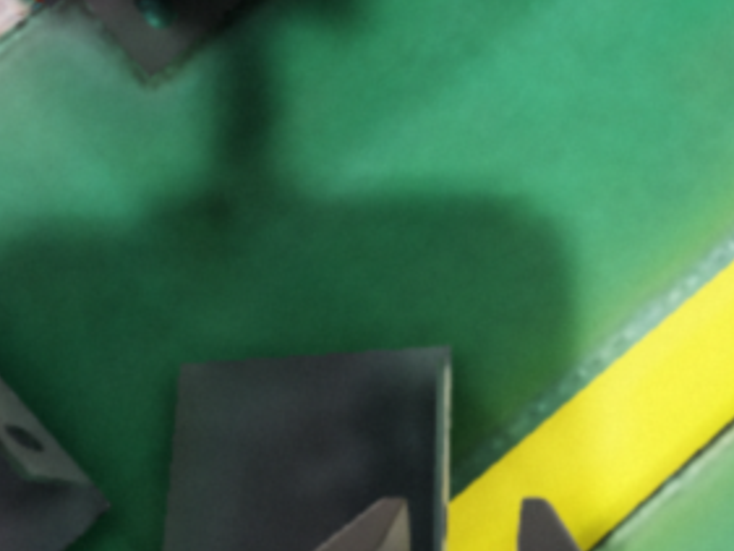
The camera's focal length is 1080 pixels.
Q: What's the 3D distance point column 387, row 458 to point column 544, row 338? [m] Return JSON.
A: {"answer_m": 0.036}
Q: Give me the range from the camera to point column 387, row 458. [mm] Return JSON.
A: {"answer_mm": 196}
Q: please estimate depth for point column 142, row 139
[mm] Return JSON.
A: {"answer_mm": 222}
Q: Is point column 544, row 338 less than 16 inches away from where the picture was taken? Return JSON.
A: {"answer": true}
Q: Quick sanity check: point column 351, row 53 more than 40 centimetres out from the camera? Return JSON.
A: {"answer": false}
